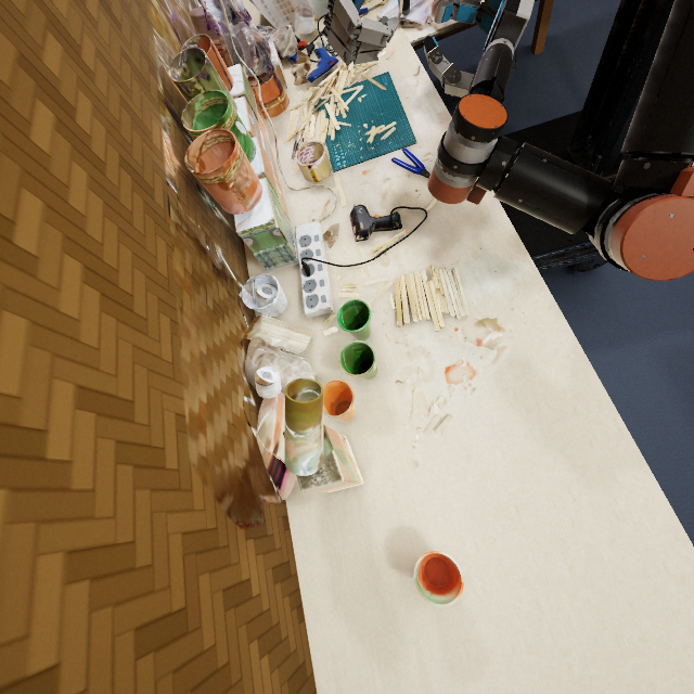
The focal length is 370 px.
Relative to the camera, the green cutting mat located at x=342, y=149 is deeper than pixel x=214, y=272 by 266 mm.
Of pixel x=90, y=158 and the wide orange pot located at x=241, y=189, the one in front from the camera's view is pixel x=90, y=158.
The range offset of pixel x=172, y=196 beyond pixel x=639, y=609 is 135 mm.
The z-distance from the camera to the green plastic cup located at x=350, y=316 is 781 mm.
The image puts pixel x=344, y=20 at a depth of 668 mm.
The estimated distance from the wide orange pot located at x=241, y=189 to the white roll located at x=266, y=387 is 383 mm.
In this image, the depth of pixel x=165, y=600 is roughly 375 mm.
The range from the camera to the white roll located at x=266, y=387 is 665 mm.
